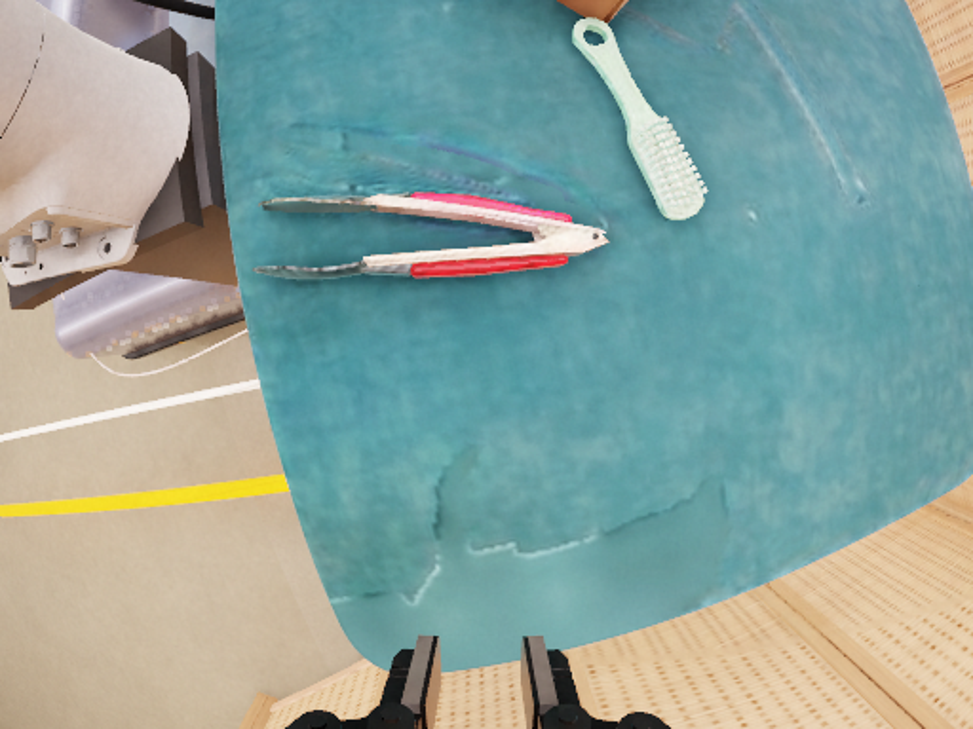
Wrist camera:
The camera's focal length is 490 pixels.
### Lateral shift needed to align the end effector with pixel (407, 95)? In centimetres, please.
5.2 centimetres left

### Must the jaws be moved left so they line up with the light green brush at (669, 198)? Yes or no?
no

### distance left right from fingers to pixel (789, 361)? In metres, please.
0.231 metres right

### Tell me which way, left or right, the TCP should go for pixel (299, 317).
left

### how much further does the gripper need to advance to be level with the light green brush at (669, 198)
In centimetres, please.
~16.4 centimetres

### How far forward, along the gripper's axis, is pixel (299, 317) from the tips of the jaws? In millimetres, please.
~179 millimetres

